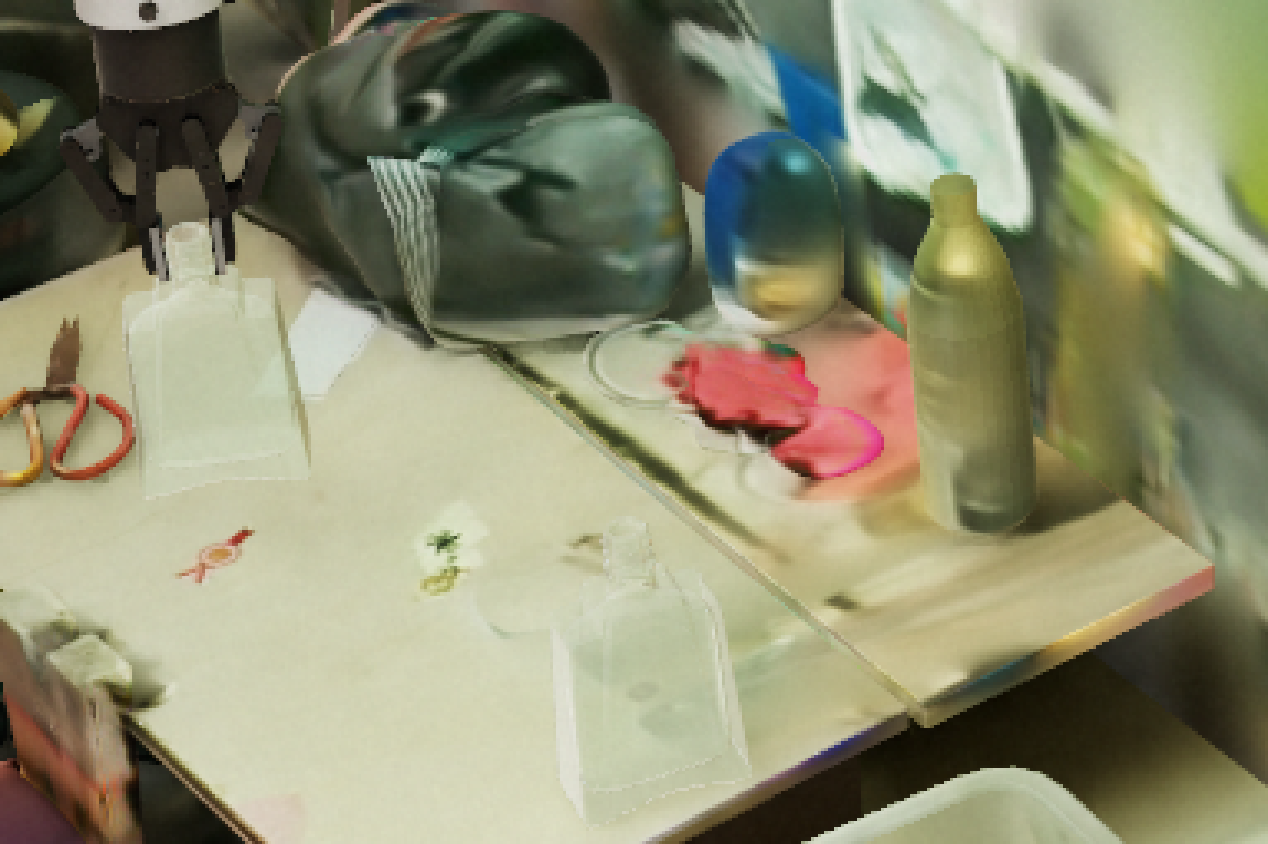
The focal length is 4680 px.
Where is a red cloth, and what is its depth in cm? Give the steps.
Pixel: (730, 369)
Endpoints: (675, 393), (817, 393)
Apparent size = 817 − 675 = 142 px
Real size ≈ 9.3 cm
Depth = focal length × real size ÷ apparent size = 4680 × 9.3 ÷ 142 = 306.5 cm
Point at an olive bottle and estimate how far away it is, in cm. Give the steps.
Pixel: (984, 362)
Endpoints: (914, 381), (1029, 371)
Apparent size = √((1029 − 914)² + (381 − 371)²) = 115 px
Real size ≈ 7.1 cm
Depth = focal length × real size ÷ apparent size = 4680 × 7.1 ÷ 115 = 288.9 cm
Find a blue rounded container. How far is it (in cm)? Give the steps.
Pixel: (773, 286)
Endpoints: (767, 132), (780, 337)
Apparent size = √((780 − 767)² + (337 − 132)²) = 205 px
Real size ≈ 13.8 cm
Depth = focal length × real size ÷ apparent size = 4680 × 13.8 ÷ 205 = 315.0 cm
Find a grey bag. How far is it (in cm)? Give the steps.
Pixel: (537, 160)
Endpoints: (397, 316), (574, 33)
Apparent size = √((574 − 397)² + (316 − 33)²) = 334 px
Real size ≈ 23.6 cm
Depth = focal length × real size ÷ apparent size = 4680 × 23.6 ÷ 334 = 330.7 cm
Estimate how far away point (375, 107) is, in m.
3.170
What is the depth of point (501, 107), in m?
3.169
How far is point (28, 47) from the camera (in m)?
3.599
